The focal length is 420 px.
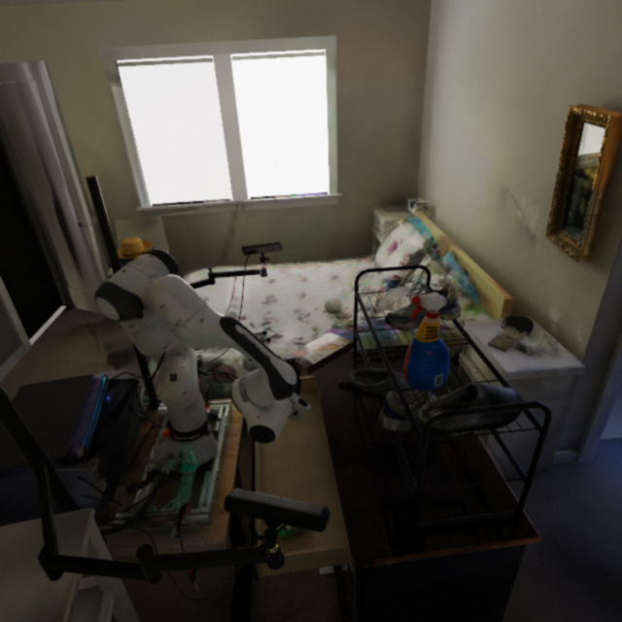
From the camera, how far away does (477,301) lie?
2522 mm

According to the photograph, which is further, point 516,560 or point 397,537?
point 516,560

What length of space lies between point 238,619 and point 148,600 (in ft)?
1.490

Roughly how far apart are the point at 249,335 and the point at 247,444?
5.250ft

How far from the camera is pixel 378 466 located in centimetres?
129.5

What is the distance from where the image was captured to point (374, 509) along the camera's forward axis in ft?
3.834

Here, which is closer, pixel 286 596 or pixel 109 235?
pixel 109 235

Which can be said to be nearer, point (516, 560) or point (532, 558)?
point (516, 560)

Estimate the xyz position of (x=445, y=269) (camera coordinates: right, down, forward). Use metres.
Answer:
(0.900, -0.276, 2.818)

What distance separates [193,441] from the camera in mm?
1323

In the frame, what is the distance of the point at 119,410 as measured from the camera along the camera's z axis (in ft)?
4.416

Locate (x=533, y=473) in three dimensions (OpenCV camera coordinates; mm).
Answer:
(544, 399, 1032)

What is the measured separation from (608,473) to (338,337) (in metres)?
1.755

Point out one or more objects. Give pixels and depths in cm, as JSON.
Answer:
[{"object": "blue cleaner spray bottle", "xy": [419, 367], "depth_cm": 108.6}, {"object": "book", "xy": [316, 354], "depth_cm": 136.9}, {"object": "black metal shoe rack", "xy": [461, 412], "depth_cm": 91.3}]

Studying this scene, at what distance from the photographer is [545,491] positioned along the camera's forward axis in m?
2.081

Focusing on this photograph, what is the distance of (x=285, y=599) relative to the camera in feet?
5.606

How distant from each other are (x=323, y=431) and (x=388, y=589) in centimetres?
56.0

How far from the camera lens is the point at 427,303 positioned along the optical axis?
3.369ft
